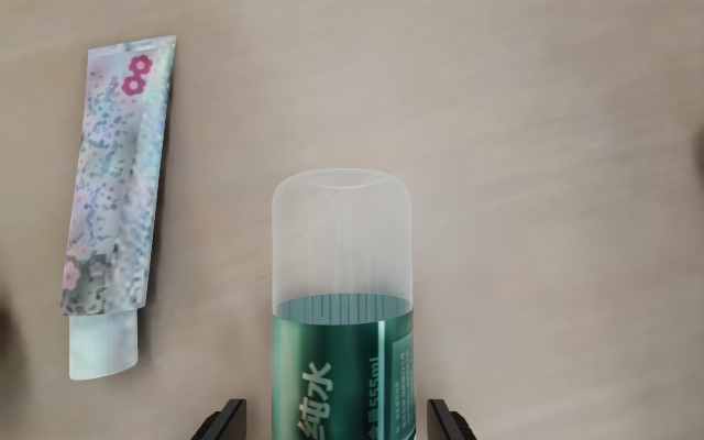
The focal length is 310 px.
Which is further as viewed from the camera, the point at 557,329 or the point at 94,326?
the point at 557,329

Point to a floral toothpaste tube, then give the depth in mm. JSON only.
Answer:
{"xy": [128, 208], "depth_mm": 157}

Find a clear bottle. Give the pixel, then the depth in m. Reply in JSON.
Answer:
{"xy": [367, 289], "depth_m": 0.116}

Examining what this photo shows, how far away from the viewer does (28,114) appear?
0.183 m

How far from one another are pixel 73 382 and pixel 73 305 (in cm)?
6.6

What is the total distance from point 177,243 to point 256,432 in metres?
0.115

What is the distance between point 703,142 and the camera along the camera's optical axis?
7.25 inches

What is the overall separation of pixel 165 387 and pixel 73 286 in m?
0.074

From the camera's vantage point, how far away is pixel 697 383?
0.176m

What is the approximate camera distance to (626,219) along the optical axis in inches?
7.13

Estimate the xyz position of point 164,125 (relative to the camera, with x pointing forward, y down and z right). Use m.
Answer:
(0.177, -0.053, -0.107)

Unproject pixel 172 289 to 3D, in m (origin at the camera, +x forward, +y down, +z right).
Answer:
(0.177, 0.040, -0.102)

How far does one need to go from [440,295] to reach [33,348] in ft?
0.759

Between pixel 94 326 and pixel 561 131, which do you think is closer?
pixel 94 326

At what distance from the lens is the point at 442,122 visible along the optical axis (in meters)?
0.184

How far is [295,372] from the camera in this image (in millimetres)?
117

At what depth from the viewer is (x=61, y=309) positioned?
0.145 meters

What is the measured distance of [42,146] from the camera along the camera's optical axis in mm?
182
